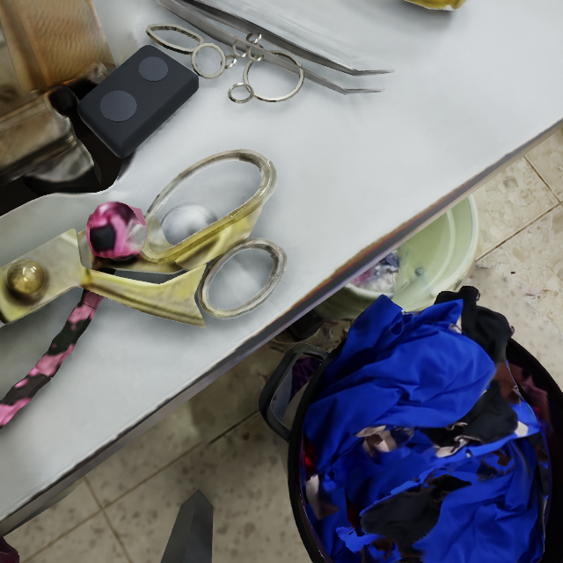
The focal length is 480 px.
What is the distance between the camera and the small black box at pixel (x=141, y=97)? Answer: Roughly 21.0 cm from the viewpoint.
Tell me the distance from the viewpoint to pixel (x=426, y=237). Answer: It's 90.7 cm away.
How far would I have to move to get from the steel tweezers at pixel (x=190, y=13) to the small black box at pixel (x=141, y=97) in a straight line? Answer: It's about 5.4 cm.
